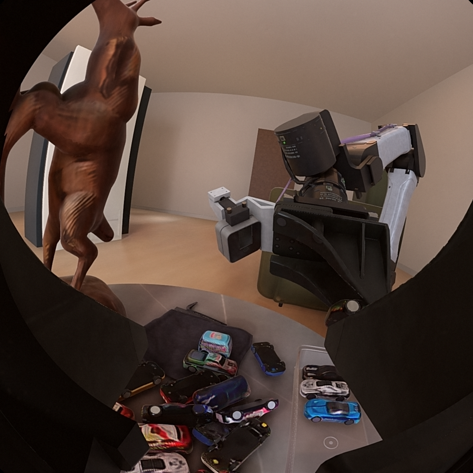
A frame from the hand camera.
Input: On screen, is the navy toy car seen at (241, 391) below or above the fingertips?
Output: below
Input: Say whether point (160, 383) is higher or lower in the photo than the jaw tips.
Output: lower
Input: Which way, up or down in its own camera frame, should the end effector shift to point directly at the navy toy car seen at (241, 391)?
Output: down
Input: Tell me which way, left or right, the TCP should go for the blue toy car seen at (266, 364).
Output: right
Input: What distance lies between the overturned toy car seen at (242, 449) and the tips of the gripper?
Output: 150 mm
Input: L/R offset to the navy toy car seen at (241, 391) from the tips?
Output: 6 mm to the right
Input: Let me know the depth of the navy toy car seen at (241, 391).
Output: 210 mm
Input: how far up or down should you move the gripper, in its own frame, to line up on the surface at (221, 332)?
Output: 151 mm down
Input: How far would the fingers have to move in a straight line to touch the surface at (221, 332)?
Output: 274 mm
